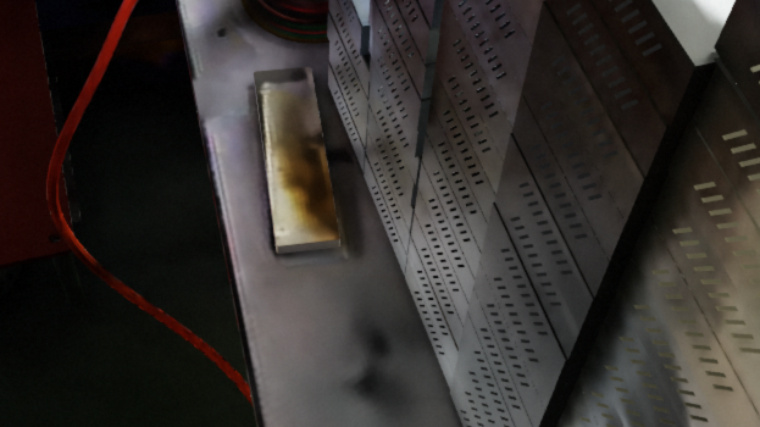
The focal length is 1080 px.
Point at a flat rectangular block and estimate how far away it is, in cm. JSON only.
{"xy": [301, 149], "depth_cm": 83.1}
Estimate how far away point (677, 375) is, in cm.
41.3
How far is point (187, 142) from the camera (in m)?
1.553
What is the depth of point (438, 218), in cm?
66.2
